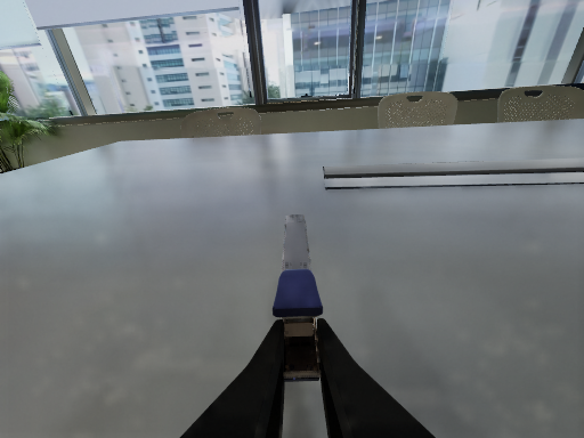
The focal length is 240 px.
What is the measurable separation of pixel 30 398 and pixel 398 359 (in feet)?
0.775

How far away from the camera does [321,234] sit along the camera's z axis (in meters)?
0.302

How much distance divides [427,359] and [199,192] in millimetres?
427

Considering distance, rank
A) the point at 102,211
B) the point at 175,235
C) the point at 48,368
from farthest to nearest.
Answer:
the point at 102,211
the point at 175,235
the point at 48,368

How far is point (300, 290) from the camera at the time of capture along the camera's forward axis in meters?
0.083

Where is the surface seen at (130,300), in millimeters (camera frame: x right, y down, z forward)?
(-148, 75, 221)

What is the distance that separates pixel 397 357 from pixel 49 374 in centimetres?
23.6

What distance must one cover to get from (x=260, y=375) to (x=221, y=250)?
232mm

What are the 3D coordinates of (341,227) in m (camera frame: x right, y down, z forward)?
(0.065, 0.011, 0.314)

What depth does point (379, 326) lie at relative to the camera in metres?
0.182

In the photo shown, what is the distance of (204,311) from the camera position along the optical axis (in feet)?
0.670

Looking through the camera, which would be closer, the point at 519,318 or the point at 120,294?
the point at 519,318

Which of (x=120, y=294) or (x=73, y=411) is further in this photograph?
(x=120, y=294)

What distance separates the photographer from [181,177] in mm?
551

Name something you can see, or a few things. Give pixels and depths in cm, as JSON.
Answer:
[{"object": "stapler", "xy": [300, 342], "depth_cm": 9.9}]

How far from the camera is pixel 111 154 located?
83.7 cm

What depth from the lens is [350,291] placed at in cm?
21.5

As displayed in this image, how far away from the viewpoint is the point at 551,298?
196 mm
